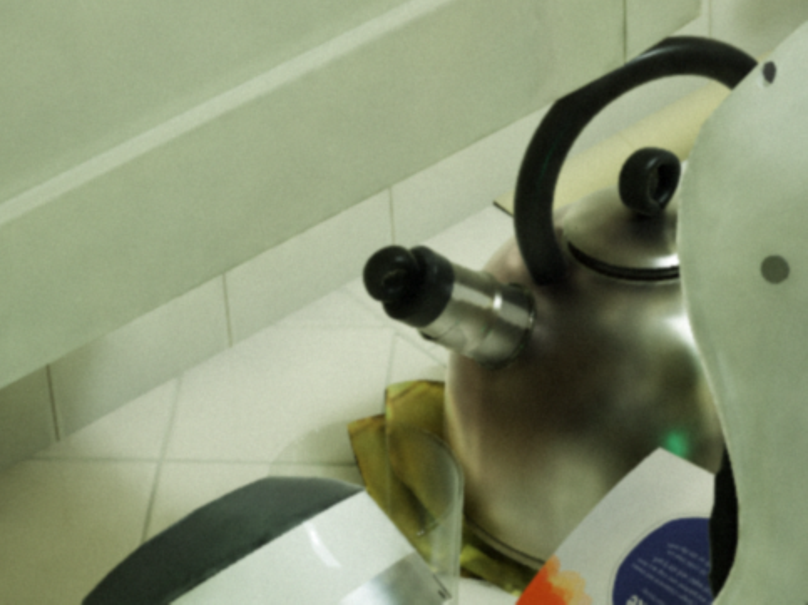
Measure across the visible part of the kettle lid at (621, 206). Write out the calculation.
Actual size ~ 5.1 cm
Opposite edges: (620, 273), (623, 163)
Apparent size = sqrt((623 - 620)**2 + (273 - 163)**2) = 110 px
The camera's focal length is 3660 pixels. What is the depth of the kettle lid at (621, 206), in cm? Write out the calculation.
Depth = focal length * actual size / apparent size = 3660 * 5.1 / 110 = 169.7 cm
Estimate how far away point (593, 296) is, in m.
1.675
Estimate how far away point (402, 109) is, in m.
1.397
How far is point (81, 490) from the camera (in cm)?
180.4
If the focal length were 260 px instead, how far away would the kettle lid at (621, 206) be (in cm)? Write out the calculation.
Depth = focal length * actual size / apparent size = 260 * 5.1 / 110 = 12.1 cm
